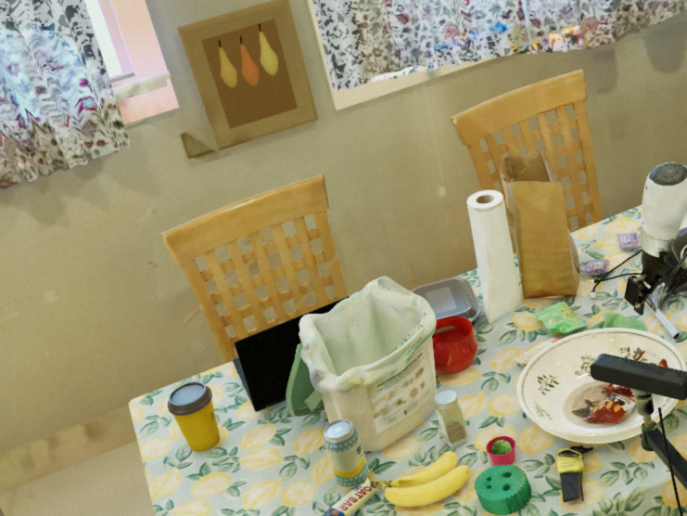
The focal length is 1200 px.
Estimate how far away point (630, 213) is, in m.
3.02
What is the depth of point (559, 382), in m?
2.43
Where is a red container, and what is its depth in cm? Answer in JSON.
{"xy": [451, 349], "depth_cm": 252.4}
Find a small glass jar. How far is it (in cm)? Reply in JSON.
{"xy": [446, 418], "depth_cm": 231.0}
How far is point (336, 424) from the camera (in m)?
2.28
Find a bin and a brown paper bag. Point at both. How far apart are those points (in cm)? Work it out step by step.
Bin: at (381, 323), depth ≈ 248.2 cm
Brown paper bag: at (534, 247), depth ≈ 269.4 cm
Offset across the image ≈ 35.5 cm
Depth offset = 269.4 − 248.2 = 21.2 cm
Distance = √(offset across the image² + depth offset²) = √(35.5² + 21.2²) = 41.3 cm
